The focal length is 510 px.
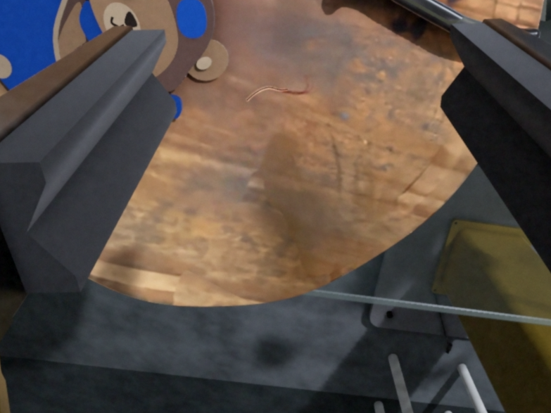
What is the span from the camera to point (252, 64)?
0.274 metres

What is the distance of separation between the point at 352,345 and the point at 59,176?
1.325 m

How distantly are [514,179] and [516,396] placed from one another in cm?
85.2

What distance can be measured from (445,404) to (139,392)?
836 mm

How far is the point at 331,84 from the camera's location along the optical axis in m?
0.277

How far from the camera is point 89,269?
75mm

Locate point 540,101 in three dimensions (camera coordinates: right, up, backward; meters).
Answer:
(0.039, 0.015, -0.073)

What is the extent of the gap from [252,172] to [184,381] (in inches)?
47.65

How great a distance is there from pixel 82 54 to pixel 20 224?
0.045 metres

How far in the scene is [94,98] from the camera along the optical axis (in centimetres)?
8.0

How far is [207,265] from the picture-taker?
326 millimetres

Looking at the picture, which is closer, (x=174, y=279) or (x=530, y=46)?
(x=530, y=46)

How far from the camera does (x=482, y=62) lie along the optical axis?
9.6 cm

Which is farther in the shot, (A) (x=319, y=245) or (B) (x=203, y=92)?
(A) (x=319, y=245)

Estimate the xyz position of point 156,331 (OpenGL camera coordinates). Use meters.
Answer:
(-0.301, -0.316, -1.317)

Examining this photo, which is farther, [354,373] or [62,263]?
[354,373]

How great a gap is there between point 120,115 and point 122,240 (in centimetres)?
23.1

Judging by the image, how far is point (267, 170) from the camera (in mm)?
299

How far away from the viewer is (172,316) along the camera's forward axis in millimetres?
1297

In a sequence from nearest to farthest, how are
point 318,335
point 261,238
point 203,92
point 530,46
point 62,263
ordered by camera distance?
point 62,263
point 530,46
point 203,92
point 261,238
point 318,335

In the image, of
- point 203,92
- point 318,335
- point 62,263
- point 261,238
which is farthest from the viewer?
point 318,335

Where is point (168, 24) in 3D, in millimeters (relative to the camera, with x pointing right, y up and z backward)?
(-54, 93, -263)

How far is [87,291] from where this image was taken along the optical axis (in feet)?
4.178
